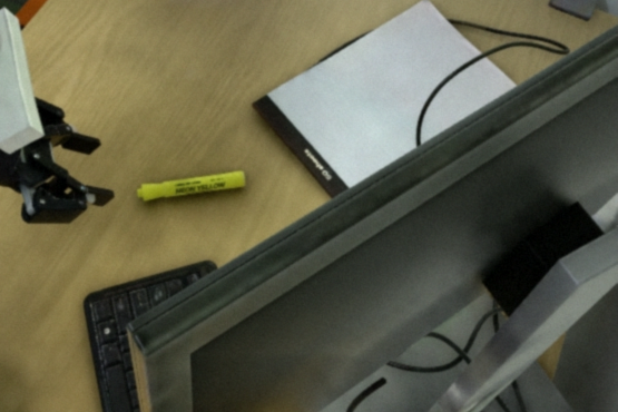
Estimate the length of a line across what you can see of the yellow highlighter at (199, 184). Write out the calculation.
Real size ≈ 9.3 cm
Endpoints: (162, 190), (244, 178)
Size in the image = √((244 - 162)² + (190 - 178)²) = 83 px
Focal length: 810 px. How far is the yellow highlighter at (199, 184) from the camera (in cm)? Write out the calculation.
Distance = focal length × real size / size in the image = 810 × 9.3 / 83 = 90.8 cm
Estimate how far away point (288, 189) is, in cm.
93.5
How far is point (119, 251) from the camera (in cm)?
88.2
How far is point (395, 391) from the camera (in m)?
0.807
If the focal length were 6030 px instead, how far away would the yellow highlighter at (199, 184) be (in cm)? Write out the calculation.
Distance = focal length × real size / size in the image = 6030 × 9.3 / 83 = 675.7 cm
